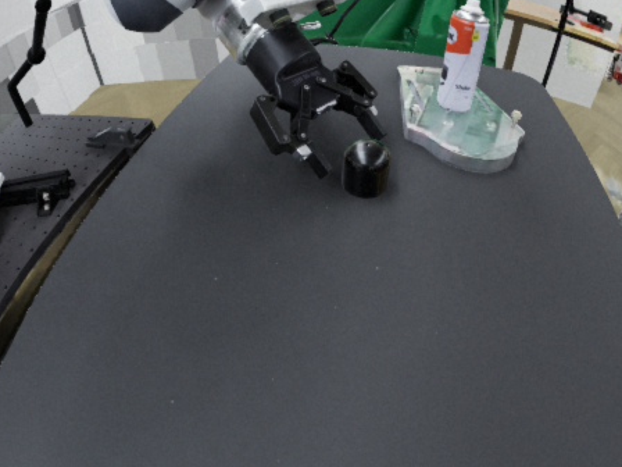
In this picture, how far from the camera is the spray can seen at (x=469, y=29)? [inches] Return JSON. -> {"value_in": 14.0}
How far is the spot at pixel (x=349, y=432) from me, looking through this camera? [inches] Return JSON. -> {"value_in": 8.9}
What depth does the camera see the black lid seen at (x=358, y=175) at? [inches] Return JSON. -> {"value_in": 14.0}
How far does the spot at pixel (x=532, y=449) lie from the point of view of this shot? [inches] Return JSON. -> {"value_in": 7.8}
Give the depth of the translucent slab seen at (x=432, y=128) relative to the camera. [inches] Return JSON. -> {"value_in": 16.9}
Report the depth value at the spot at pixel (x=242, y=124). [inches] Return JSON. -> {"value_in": 19.1}
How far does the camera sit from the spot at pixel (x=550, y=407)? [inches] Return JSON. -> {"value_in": 8.6}
